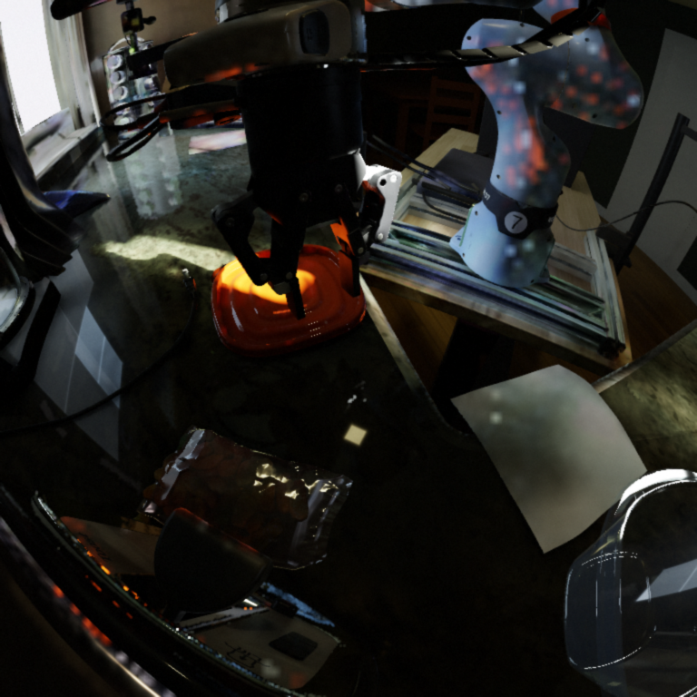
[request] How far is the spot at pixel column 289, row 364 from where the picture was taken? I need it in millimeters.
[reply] 313 mm
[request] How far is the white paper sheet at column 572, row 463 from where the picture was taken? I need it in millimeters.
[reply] 250 mm
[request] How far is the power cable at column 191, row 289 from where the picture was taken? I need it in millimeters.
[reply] 356 mm
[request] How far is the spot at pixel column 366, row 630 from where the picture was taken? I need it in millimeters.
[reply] 176 mm
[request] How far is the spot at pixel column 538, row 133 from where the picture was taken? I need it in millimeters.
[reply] 341 mm
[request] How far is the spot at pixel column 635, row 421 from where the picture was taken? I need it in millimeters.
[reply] 277 mm
